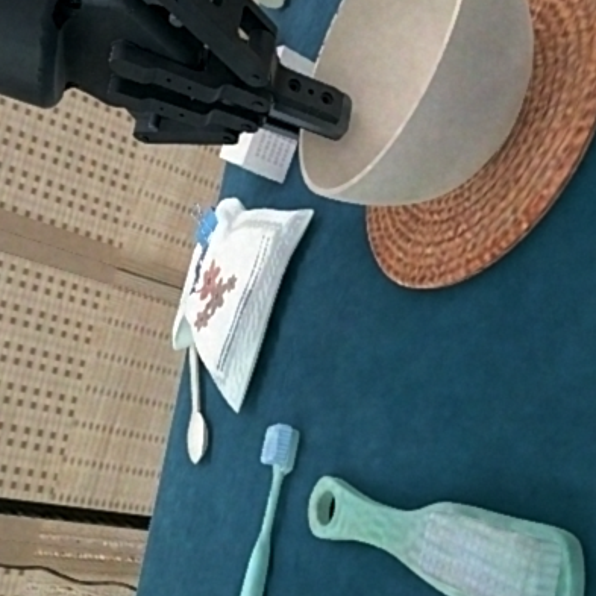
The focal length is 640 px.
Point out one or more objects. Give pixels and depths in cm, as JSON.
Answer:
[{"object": "white pouch", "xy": [207, 314], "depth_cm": 49.2}]

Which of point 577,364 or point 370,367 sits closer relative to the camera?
point 577,364

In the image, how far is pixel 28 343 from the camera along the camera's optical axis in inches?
40.95

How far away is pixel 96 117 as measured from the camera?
3.847 feet

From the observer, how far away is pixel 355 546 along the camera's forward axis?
0.296 meters

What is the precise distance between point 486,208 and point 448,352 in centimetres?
6.5

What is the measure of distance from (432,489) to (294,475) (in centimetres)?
12.3

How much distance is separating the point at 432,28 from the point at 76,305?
0.903m

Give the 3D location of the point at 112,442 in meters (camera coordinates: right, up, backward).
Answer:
(-0.305, -0.240, -1.059)

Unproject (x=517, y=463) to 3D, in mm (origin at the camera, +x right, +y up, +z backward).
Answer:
(82, -61, -227)

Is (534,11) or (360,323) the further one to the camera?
(360,323)

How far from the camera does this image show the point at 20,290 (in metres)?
1.058

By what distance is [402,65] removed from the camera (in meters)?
0.326

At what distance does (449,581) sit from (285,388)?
8.36 inches

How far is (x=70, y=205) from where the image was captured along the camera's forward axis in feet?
3.699

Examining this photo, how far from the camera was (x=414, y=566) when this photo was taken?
0.799 ft

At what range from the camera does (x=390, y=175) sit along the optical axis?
24.6 cm

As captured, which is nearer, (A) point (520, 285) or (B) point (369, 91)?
(A) point (520, 285)
